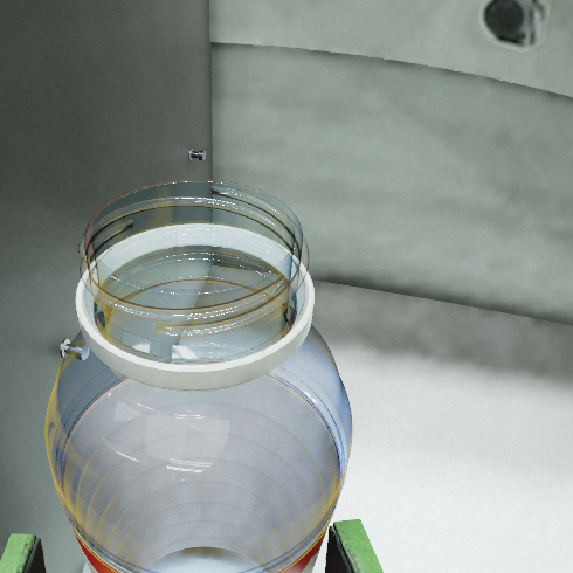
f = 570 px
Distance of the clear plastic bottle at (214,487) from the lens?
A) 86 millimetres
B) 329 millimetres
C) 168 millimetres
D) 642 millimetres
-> A
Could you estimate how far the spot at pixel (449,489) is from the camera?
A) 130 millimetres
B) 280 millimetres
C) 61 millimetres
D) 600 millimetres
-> B
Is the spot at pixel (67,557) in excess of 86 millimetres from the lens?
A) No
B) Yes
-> B
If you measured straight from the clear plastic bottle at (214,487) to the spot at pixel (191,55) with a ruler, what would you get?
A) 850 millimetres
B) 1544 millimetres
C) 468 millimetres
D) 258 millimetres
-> D
